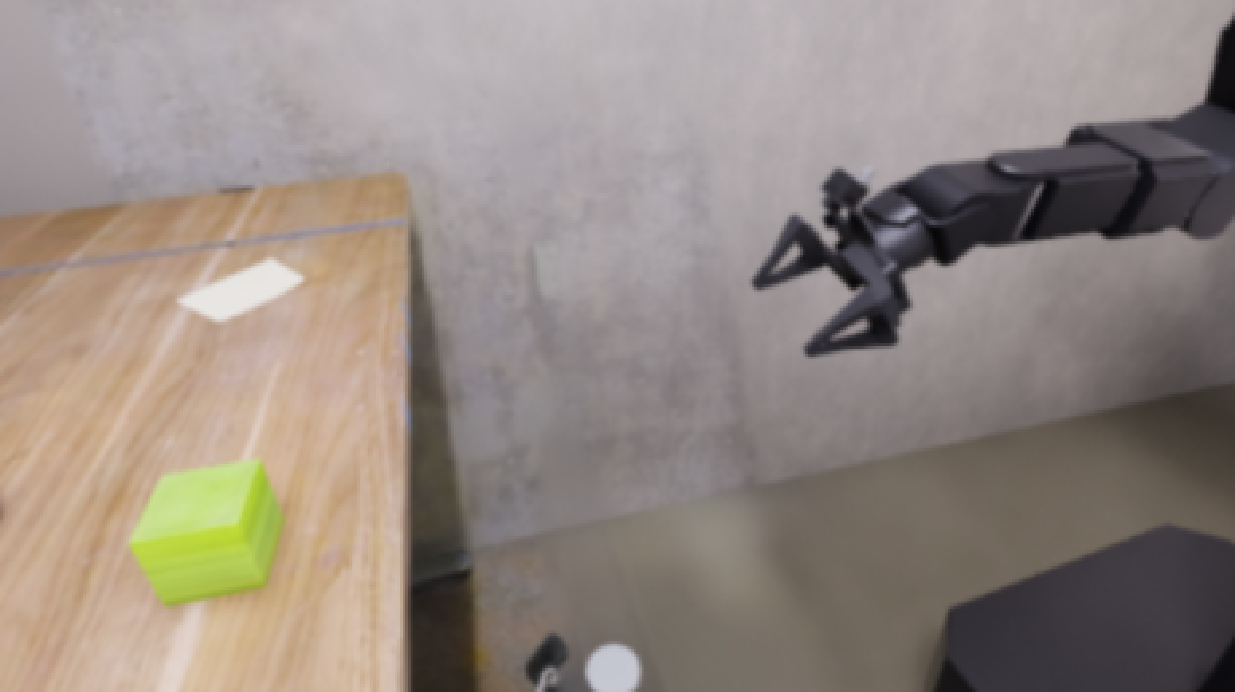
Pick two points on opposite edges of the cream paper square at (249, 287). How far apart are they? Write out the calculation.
Real size: about 10.1 cm
Opposite edges: (198, 311), (289, 270)
Size in pixels = sqrt((289 - 198)^2 + (311 - 270)^2) = 100 px
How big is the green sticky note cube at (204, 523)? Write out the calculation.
Real size: about 7.5 cm
Opposite edges: (195, 469), (218, 598)
Size in pixels = sqrt((218 - 195)^2 + (598 - 469)^2) = 131 px
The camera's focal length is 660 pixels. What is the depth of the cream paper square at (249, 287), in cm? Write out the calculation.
Distance = focal length * real size / size in pixels = 660 * 10.1 / 100 = 66.7 cm
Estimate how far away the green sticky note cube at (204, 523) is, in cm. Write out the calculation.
Distance = focal length * real size / size in pixels = 660 * 7.5 / 131 = 37.8 cm
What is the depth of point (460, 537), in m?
1.460
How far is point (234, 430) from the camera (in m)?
0.512
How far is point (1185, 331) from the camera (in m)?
1.758
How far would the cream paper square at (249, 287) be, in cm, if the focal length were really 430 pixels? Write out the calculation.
Distance = focal length * real size / size in pixels = 430 * 10.1 / 100 = 43.4 cm
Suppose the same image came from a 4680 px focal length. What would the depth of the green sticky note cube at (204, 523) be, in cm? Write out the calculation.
Distance = focal length * real size / size in pixels = 4680 * 7.5 / 131 = 267.9 cm
